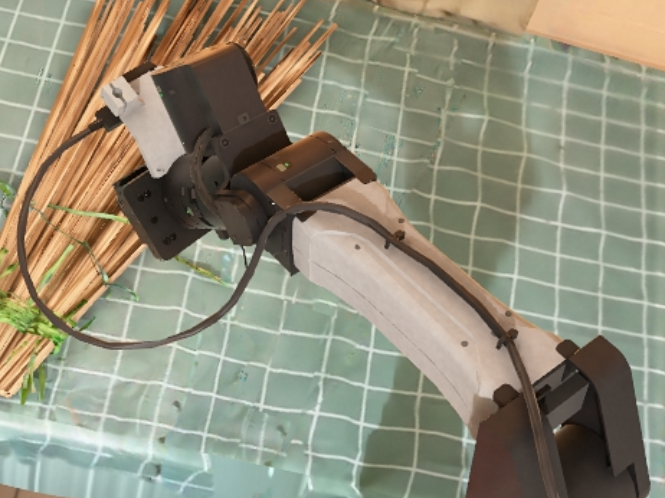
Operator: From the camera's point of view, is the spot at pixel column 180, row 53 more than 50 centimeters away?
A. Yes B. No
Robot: A
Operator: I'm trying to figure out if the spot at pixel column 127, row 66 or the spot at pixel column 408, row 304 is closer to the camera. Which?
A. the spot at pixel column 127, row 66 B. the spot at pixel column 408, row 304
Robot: B
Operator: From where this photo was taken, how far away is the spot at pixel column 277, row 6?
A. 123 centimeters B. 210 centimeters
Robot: A
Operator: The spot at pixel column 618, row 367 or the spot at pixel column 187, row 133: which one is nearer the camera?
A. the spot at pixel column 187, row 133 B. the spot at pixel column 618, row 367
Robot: B
